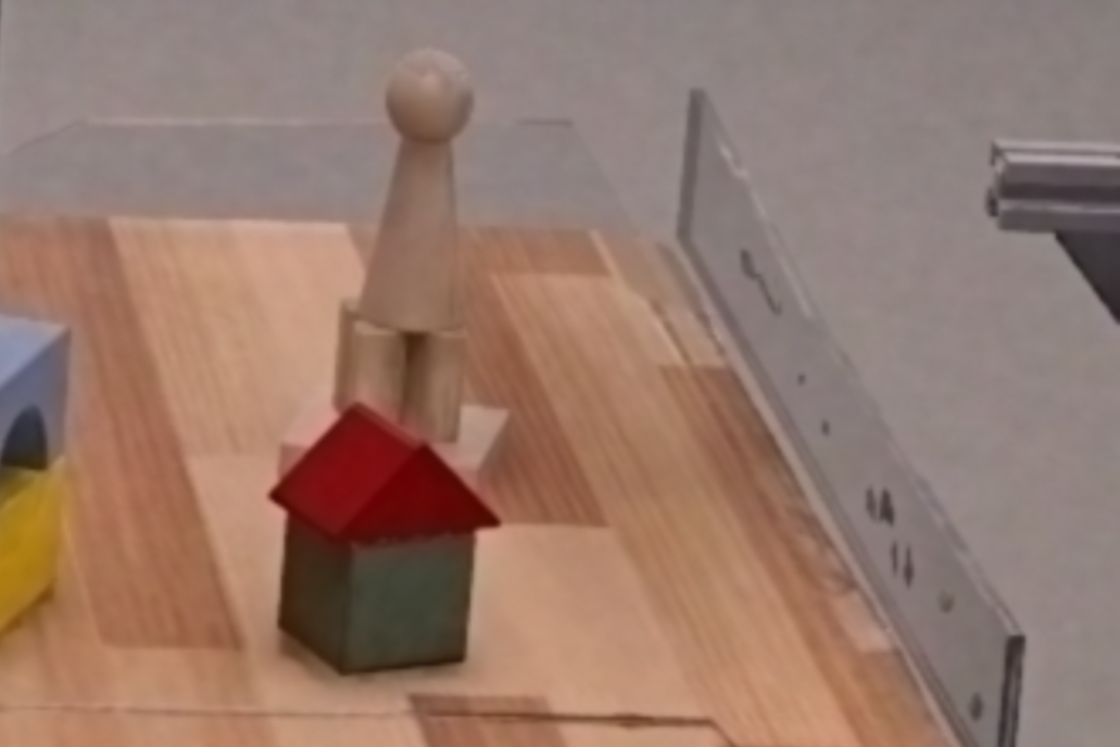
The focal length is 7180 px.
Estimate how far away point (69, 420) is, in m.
1.617
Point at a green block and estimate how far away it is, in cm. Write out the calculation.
Pixel: (336, 610)
Edges: (280, 591), (469, 608)
Size in the image = sqrt((469 - 280)^2 + (608 - 591)^2) = 190 px
Actual size ≈ 4.0 cm
Depth = focal length * actual size / size in the image = 7180 * 4.0 / 190 = 151.2 cm
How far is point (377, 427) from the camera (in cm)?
147.0
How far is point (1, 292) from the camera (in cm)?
170.6
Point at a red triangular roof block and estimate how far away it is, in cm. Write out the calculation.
Pixel: (360, 468)
Edges: (362, 540), (429, 446)
Size in the image = sqrt((429 - 362)^2 + (540 - 446)^2) = 115 px
Actual size ≈ 2.3 cm
Depth = focal length * actual size / size in the image = 7180 * 2.3 / 115 = 143.6 cm
